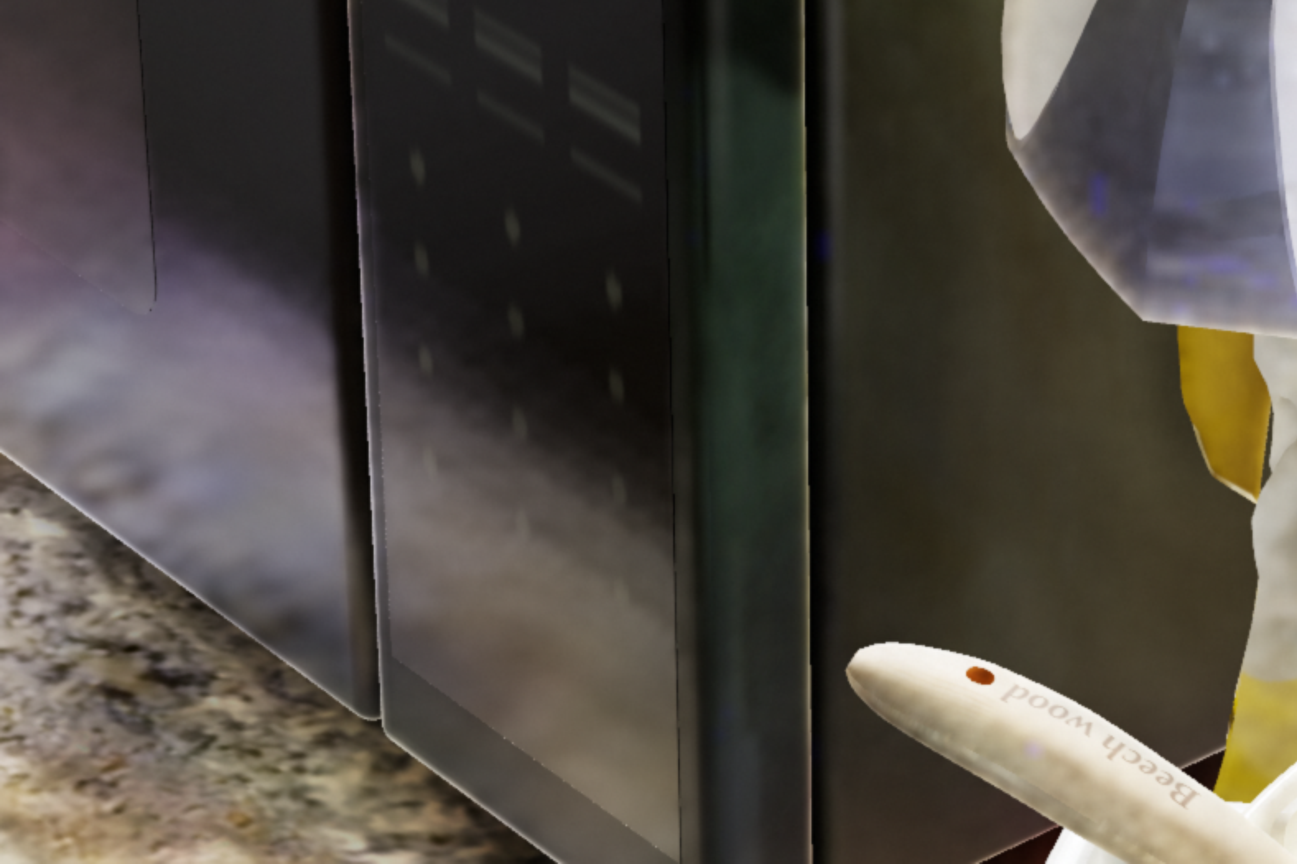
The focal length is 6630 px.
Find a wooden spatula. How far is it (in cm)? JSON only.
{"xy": [1031, 764], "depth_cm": 118.1}
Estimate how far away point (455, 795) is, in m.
1.530
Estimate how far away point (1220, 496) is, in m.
1.482
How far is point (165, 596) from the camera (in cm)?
160.6
